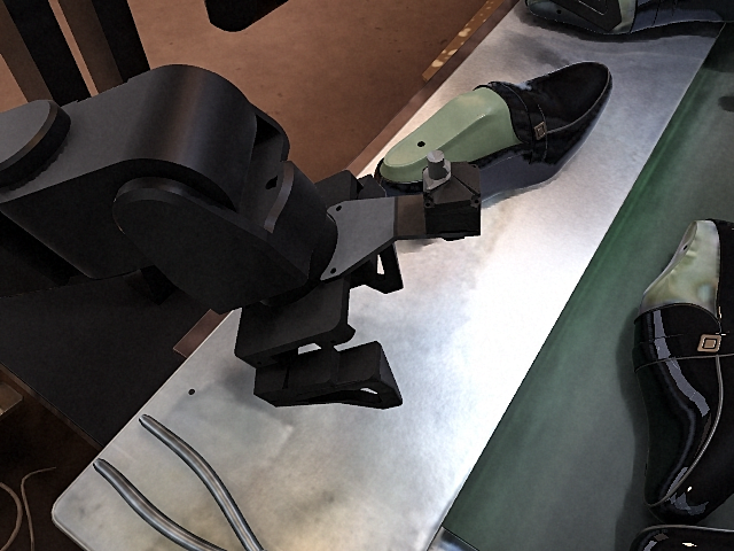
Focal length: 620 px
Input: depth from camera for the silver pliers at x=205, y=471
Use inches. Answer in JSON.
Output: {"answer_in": 16.1}
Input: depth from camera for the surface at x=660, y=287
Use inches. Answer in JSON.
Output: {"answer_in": 19.3}
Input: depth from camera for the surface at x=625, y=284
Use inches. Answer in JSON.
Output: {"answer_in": 21.8}
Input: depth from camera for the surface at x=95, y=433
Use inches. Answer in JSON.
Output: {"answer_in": 37.9}
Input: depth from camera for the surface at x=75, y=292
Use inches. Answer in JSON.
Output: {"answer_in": 44.0}
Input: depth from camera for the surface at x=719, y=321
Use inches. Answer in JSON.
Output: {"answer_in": 17.8}
